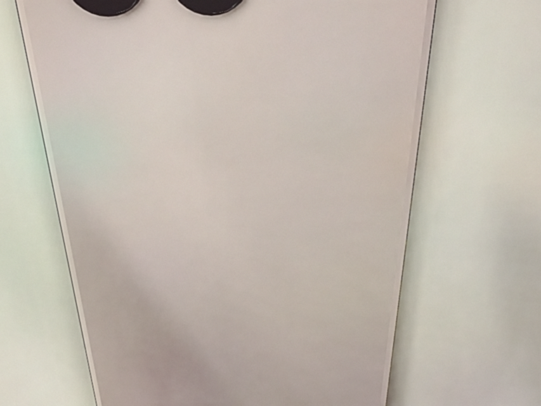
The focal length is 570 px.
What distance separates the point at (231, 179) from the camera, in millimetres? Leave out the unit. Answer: 116
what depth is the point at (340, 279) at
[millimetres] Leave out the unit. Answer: 128
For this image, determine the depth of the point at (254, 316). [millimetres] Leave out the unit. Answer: 132
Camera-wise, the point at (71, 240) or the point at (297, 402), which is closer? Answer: point at (71, 240)
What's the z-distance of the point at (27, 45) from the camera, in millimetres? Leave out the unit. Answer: 104
